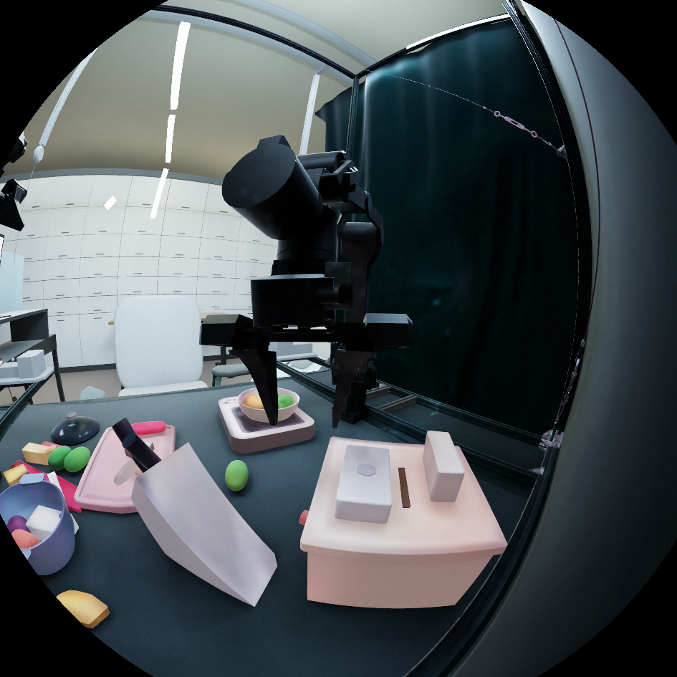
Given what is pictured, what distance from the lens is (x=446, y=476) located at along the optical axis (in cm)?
17.4

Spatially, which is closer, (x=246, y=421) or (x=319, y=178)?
(x=319, y=178)

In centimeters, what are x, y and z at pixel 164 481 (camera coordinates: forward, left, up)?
(15.9, 14.0, -11.3)

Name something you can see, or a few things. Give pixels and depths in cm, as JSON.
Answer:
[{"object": "green ellipsoid", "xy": [233, 482], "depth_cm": 29.7}, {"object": "white tapered block", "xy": [165, 502], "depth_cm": 14.8}, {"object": "white toy stove", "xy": [239, 433], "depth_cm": 40.6}, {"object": "black pot lid", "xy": [70, 430], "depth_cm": 29.4}]

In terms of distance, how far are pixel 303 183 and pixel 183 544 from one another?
28.6cm

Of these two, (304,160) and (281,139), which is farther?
(304,160)

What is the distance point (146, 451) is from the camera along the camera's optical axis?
0.527 feet

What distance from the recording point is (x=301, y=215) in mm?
176

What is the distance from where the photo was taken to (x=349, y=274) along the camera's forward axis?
6.55 inches

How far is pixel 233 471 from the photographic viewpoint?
0.315m

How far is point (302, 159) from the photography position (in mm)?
223

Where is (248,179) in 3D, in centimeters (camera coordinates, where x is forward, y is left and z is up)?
(14.8, 6.0, 10.6)

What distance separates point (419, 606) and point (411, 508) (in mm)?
116

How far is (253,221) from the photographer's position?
170 mm

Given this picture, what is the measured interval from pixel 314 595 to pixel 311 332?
241mm

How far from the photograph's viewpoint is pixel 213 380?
1145 mm

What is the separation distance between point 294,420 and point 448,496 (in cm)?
35.2
